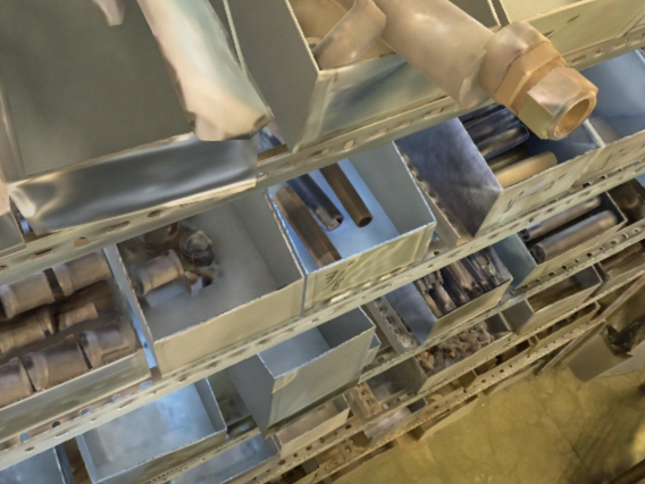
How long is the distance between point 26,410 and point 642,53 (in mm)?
664

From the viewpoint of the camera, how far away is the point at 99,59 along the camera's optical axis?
35.0 cm

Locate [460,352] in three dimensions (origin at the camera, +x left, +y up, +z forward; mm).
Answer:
(-238, -191, 1150)

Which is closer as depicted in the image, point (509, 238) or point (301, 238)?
point (301, 238)

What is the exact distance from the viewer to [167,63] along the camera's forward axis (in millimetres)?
255

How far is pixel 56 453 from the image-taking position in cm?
69.1

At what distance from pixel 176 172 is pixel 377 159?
14.21 inches

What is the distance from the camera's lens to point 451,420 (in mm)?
1768

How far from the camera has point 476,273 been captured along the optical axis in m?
0.899

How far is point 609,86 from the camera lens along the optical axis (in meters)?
0.738

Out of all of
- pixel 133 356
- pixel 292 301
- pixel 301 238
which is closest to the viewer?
pixel 133 356

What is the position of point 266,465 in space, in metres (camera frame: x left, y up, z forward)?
(0.086, -0.341, 1.015)

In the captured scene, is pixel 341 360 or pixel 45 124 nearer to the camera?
pixel 45 124

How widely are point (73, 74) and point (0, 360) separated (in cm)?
28.0

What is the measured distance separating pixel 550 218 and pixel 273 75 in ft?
2.195

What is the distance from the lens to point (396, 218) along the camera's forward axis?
25.29 inches

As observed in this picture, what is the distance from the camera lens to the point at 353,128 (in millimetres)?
360

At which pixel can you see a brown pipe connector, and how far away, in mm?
(478, 60), 268 mm
